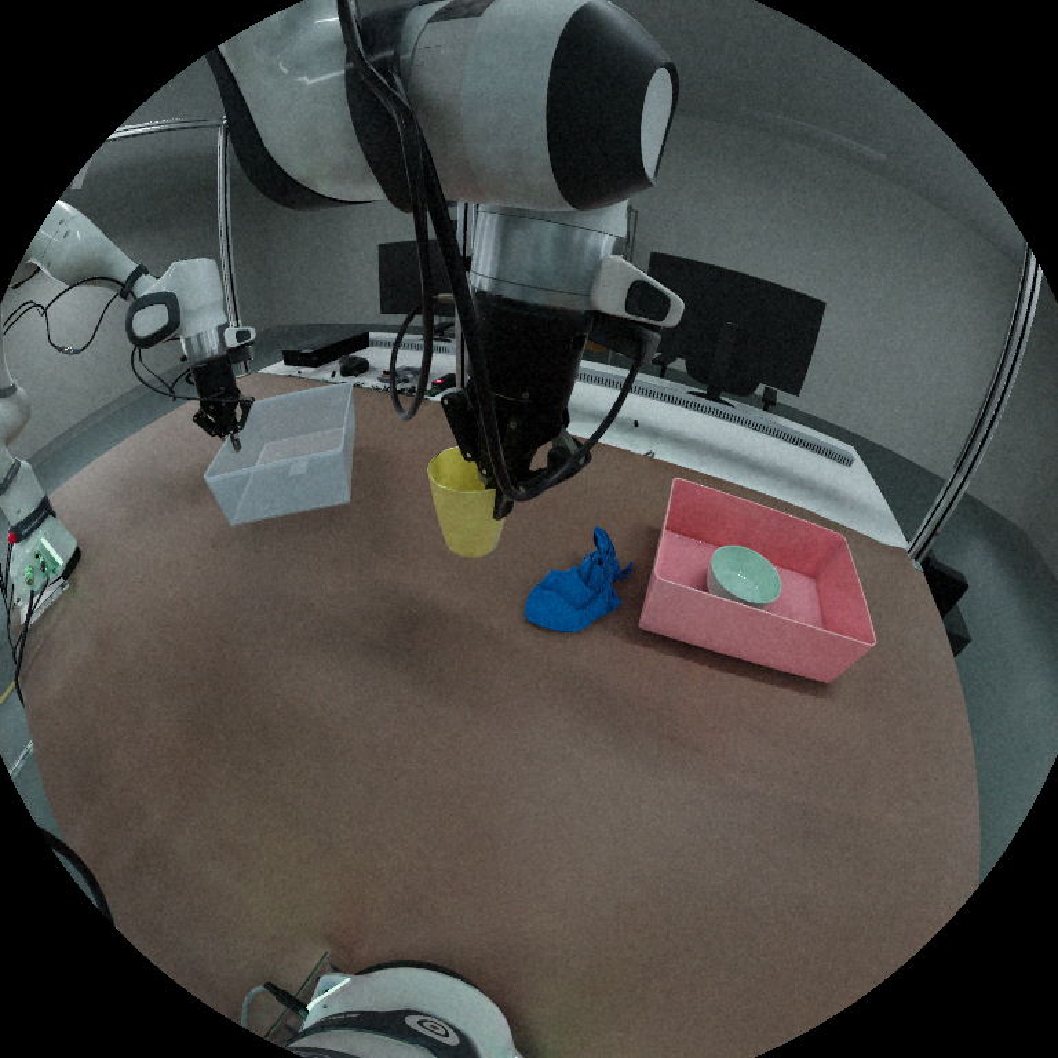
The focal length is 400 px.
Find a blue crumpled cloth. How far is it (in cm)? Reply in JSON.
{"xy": [579, 608], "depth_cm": 49.5}
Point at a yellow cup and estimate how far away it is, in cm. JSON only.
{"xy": [456, 484], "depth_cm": 38.4}
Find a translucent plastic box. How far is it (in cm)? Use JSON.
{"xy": [287, 438], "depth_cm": 75.3}
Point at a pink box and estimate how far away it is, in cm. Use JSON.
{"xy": [823, 579], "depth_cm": 54.3}
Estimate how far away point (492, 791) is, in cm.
32.8
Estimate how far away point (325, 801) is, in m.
0.29
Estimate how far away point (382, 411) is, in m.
0.97
